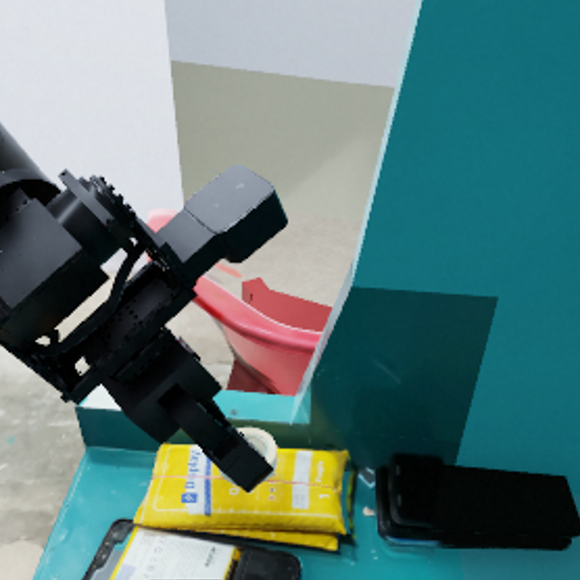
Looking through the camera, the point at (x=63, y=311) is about 37 cm away.
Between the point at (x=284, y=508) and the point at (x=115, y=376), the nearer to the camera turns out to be the point at (x=115, y=376).
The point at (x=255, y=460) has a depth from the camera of 47 cm.
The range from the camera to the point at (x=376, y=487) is 58 cm.
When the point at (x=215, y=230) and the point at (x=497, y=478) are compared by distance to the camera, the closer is the point at (x=215, y=230).
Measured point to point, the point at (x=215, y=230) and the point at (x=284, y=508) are 26 cm apart.
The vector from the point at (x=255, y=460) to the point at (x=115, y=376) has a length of 13 cm.
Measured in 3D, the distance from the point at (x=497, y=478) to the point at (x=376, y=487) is 10 cm.
